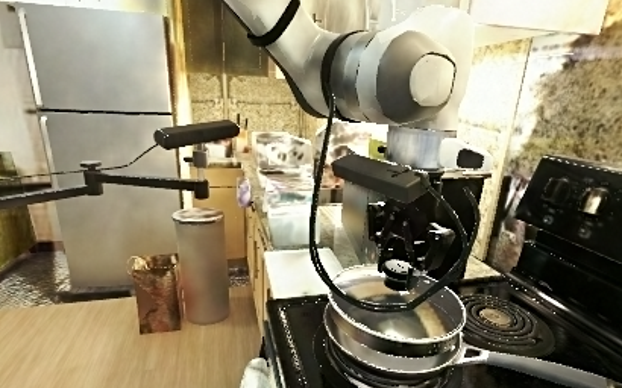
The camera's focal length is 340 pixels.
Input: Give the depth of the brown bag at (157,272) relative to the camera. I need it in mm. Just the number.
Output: 1793
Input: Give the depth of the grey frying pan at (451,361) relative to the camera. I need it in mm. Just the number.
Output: 452
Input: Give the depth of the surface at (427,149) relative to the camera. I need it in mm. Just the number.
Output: 413
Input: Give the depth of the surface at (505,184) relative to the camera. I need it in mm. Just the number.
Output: 936
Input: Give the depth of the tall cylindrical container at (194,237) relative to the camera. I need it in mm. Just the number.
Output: 1785
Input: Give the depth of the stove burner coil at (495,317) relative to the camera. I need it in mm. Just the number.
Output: 625
